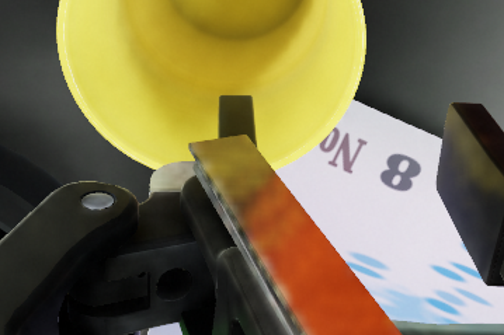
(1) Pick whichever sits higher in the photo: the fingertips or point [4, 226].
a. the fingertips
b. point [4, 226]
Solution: a
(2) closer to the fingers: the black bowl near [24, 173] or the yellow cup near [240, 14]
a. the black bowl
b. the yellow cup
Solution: b
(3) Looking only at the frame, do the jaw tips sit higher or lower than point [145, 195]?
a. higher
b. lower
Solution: a
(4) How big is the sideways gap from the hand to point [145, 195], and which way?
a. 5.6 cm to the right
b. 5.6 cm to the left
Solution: b
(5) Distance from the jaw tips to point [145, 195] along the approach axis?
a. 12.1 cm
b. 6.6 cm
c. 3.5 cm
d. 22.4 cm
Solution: a
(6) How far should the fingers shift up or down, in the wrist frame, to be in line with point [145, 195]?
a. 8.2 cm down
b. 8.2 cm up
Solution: a
